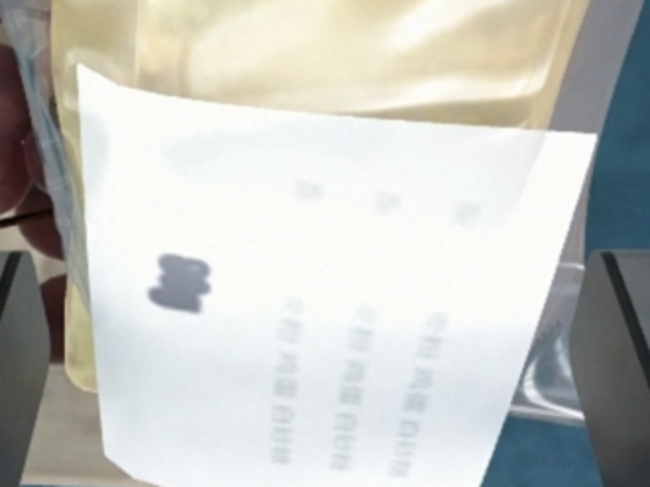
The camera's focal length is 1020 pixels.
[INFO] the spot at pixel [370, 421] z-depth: 138 mm
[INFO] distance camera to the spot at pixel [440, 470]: 149 mm
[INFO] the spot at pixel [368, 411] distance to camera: 137 mm
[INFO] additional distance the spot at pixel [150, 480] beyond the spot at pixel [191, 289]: 36 mm
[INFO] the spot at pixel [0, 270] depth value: 124 mm
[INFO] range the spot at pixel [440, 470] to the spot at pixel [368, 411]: 19 mm
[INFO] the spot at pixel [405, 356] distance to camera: 128 mm
